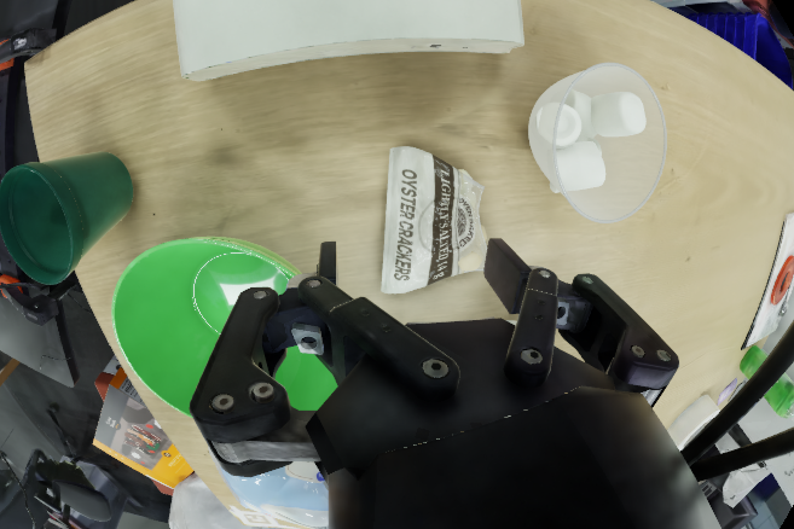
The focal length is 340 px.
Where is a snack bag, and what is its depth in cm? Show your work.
Pixel: (438, 250)
Edge pixels: (385, 219), (482, 225)
Apparent size = sqrt((482 - 385)^2 + (225 - 219)^2) = 97 px
Actual size: about 6.2 cm
Distance from the camera = focal length * actual size / apparent size = 340 * 6.2 / 97 = 21.7 cm
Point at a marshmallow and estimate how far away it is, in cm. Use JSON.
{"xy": [620, 116], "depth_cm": 14.1}
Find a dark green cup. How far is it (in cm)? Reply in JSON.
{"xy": [52, 237], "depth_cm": 17.6}
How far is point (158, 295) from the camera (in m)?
0.220
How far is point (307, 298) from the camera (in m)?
0.113
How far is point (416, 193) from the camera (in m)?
0.204
